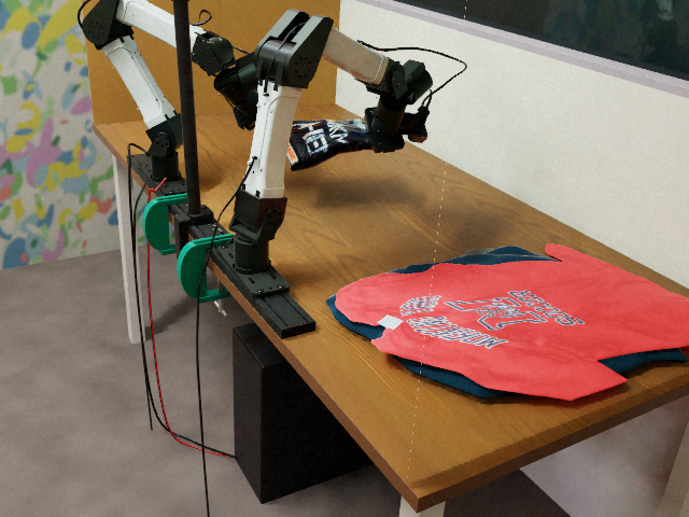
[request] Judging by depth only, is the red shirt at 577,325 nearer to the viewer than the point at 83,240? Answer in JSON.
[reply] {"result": true}
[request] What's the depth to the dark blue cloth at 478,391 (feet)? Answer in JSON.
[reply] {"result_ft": 3.4}
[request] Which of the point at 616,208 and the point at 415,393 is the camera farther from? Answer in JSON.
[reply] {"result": "point at 616,208"}
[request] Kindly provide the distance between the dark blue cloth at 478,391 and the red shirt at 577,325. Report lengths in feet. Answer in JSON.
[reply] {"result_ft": 0.9}
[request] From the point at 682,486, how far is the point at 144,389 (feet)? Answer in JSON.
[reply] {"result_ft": 5.0}
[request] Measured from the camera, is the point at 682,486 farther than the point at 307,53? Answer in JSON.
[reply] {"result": true}
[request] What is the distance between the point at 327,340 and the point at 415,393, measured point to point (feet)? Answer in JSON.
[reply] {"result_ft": 0.6}
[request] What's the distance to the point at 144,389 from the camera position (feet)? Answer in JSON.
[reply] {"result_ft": 7.3}
